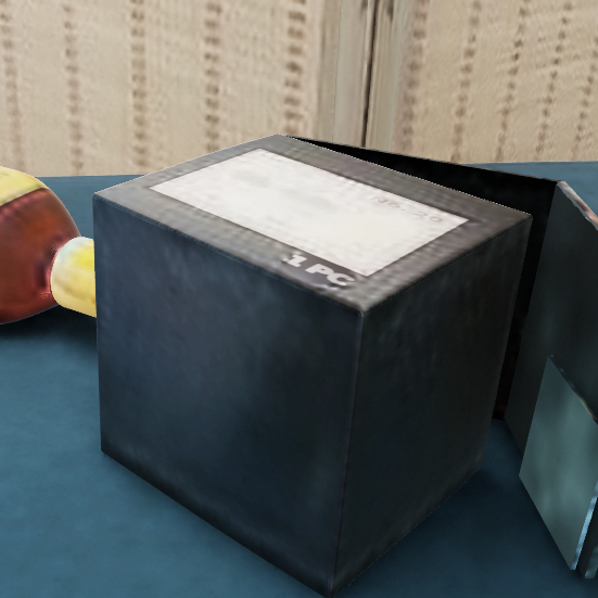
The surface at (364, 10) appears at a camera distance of fifty-eight centimetres.
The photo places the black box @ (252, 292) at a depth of twenty-four centimetres.
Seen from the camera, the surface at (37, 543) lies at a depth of twenty-eight centimetres.
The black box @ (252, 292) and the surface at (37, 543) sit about eleven centimetres from each other.
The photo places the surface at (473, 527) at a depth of thirty centimetres.
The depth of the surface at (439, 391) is twenty-seven centimetres.
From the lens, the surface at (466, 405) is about twenty-nine centimetres away.
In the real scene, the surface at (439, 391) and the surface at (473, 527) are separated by six centimetres, point to point.
